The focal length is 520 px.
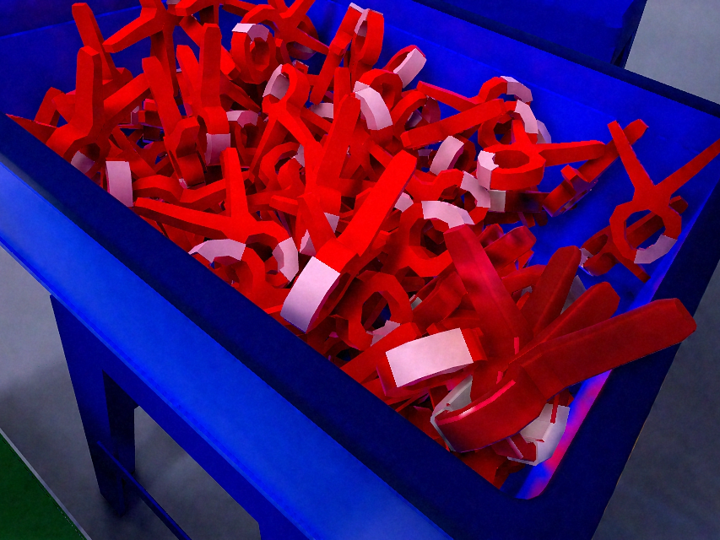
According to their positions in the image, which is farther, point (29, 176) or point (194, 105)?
point (194, 105)

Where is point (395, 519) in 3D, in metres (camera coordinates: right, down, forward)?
(0.012, 0.082, 0.172)

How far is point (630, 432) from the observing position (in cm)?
14.2

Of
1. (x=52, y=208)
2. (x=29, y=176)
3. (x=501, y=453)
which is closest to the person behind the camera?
(x=501, y=453)

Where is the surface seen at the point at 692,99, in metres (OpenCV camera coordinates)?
(0.198, -0.101, 0.300)

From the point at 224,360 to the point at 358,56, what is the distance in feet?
0.888

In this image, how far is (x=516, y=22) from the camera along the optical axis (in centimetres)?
69.1

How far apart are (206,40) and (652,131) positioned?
28.0 centimetres

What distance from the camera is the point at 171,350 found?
241 mm

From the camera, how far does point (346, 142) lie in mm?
269

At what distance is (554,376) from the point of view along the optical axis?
15.6 cm

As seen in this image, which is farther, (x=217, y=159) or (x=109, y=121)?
(x=217, y=159)

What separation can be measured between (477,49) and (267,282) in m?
0.242

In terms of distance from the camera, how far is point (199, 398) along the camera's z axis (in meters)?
0.255

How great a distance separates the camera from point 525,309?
190mm

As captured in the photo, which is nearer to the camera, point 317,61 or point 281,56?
point 281,56

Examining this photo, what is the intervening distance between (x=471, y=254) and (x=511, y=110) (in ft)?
0.677

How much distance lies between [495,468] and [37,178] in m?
0.205

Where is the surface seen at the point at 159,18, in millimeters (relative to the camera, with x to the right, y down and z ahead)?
(-133, -167, 353)

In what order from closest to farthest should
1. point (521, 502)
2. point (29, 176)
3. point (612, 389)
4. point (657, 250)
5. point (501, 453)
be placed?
point (521, 502) → point (612, 389) → point (501, 453) → point (29, 176) → point (657, 250)

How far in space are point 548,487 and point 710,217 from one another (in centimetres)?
15.6

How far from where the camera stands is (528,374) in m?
0.158

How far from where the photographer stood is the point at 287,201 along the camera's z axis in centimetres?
29.9
